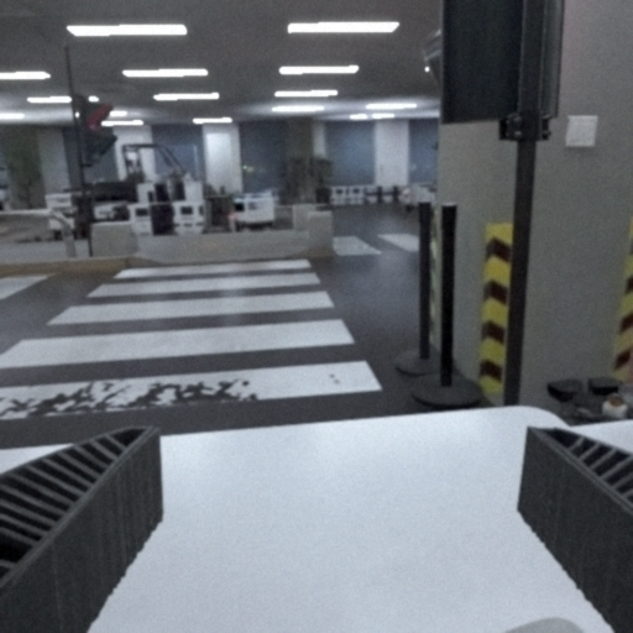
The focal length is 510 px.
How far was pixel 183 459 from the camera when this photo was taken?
21.69 inches

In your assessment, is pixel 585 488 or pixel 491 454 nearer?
pixel 585 488

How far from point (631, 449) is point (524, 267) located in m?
0.921

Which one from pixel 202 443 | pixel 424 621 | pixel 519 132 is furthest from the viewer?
pixel 519 132

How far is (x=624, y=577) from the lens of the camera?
0.313 feet

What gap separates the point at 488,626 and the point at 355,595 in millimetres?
91

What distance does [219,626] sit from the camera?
34.4 cm

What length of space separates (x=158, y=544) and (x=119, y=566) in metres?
0.349

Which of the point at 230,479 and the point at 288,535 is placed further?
the point at 230,479

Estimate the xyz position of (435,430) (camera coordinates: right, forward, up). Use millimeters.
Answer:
(138, 588, -132)

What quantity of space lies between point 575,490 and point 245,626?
0.306 m

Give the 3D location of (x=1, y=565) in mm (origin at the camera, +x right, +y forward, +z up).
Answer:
(-50, 81, -40)

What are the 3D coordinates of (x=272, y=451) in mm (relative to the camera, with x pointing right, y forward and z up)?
(-48, 558, -148)

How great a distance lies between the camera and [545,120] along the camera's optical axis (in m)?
1.358

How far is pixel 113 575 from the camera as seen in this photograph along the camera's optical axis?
0.359 feet

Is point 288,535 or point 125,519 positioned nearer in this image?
point 125,519

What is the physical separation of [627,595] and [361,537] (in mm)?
354

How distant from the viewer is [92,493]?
0.102 metres

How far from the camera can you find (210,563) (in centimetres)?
40.0

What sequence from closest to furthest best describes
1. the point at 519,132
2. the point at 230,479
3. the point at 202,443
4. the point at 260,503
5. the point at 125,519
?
the point at 125,519, the point at 260,503, the point at 230,479, the point at 202,443, the point at 519,132

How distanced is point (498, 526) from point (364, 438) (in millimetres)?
184

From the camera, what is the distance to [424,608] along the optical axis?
0.350 m

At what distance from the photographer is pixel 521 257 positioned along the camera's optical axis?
4.753 feet
